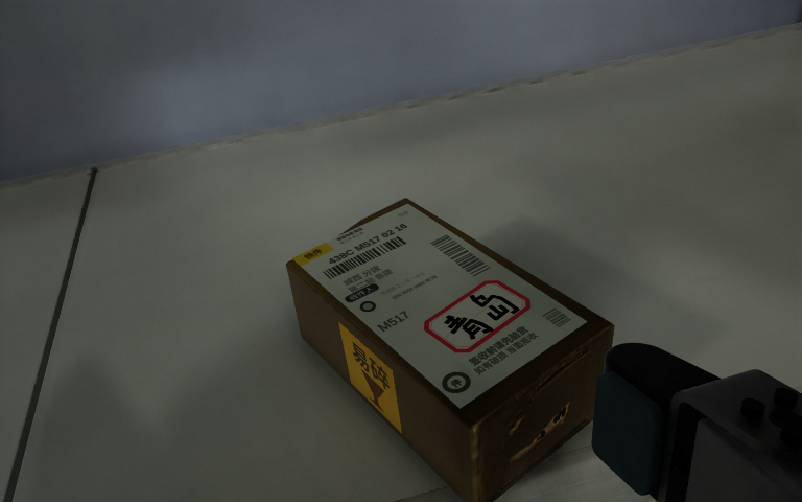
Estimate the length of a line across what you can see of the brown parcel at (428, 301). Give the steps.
Real size ≈ 15.0 cm
Opposite edges: (353, 225), (566, 441)
Size in pixels = √((566 - 353)² + (441 - 225)²) = 303 px
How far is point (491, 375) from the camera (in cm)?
26.7
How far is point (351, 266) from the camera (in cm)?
33.2
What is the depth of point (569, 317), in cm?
28.9
